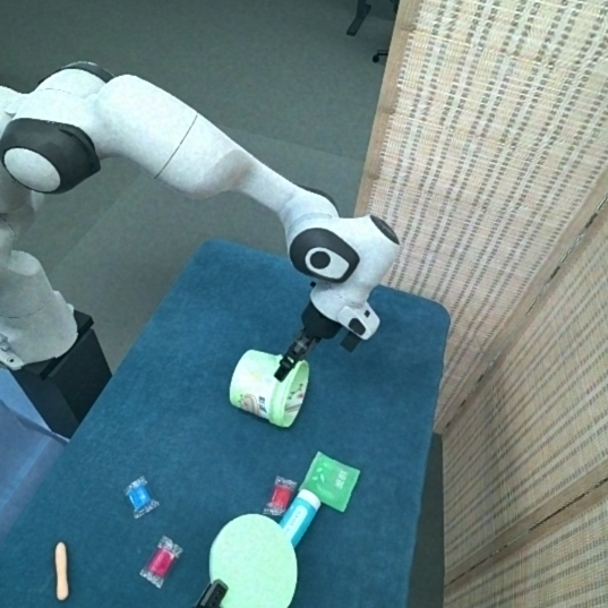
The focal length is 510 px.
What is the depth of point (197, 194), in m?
0.709
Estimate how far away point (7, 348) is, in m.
1.064
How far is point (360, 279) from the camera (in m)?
0.820
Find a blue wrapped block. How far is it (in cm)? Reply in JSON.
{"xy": [139, 495], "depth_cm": 94.4}
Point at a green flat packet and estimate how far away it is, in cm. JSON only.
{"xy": [331, 479], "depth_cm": 100.9}
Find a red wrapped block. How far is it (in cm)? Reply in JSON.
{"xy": [287, 490], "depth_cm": 97.9}
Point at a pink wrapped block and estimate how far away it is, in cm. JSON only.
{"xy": [163, 563], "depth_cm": 87.6}
